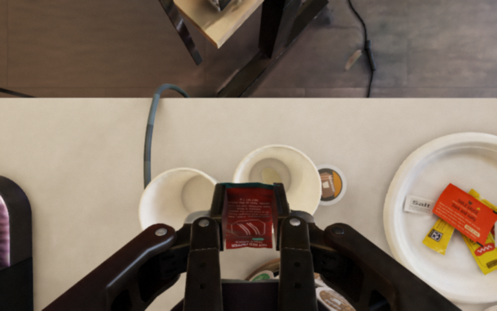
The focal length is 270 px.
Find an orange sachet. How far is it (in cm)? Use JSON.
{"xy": [452, 202], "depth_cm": 37.1}
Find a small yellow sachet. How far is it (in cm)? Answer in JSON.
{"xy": [431, 240], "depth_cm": 37.6}
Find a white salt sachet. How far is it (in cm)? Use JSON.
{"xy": [415, 206], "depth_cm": 37.8}
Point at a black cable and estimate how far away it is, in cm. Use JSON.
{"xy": [373, 68], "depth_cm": 121.4}
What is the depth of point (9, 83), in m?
1.266
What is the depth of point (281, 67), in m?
1.246
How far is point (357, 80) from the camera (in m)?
1.240
